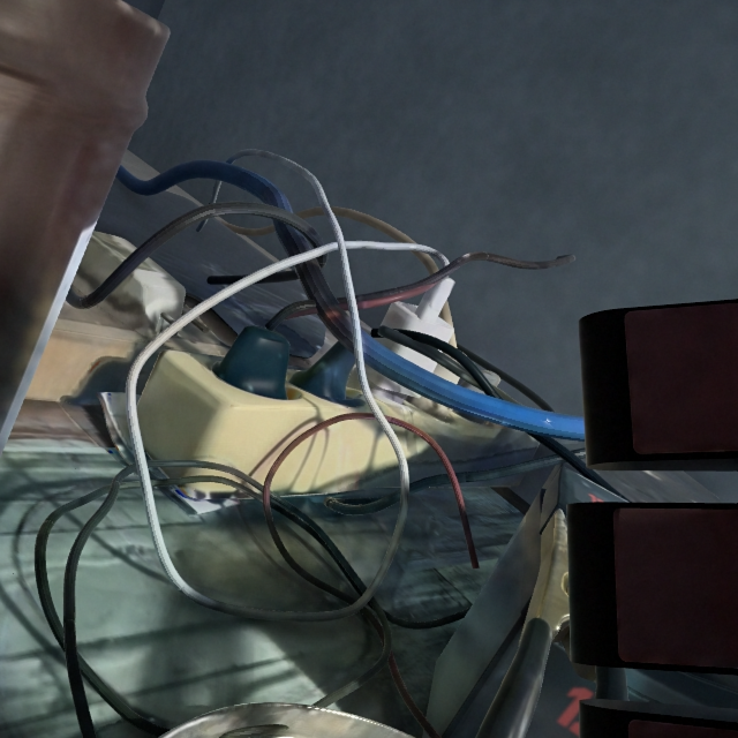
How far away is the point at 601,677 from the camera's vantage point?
0.19 meters

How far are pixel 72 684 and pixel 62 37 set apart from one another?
138 mm

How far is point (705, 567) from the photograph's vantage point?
125 mm

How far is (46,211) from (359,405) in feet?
0.86

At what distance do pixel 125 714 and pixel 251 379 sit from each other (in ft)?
0.51

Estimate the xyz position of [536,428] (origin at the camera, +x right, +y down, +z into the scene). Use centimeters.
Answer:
(6.8, 2.4, 33.0)

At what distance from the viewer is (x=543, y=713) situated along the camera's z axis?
237 mm

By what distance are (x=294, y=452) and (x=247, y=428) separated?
0.122 ft

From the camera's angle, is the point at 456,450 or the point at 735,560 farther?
the point at 456,450

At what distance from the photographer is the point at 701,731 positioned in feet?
0.39

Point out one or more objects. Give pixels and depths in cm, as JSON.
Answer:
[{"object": "white cable", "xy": [358, 353], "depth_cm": 32.6}, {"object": "thin cable", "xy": [430, 278], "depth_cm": 36.0}]

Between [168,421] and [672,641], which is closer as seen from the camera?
[672,641]

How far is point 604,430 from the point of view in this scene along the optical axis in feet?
0.44

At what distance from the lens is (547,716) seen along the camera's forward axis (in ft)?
0.78

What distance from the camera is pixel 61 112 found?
0.362 feet

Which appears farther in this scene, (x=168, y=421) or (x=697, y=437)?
(x=168, y=421)

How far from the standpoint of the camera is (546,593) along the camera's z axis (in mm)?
207

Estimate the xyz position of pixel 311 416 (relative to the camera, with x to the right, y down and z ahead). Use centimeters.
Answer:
(-2.5, 2.1, 35.1)
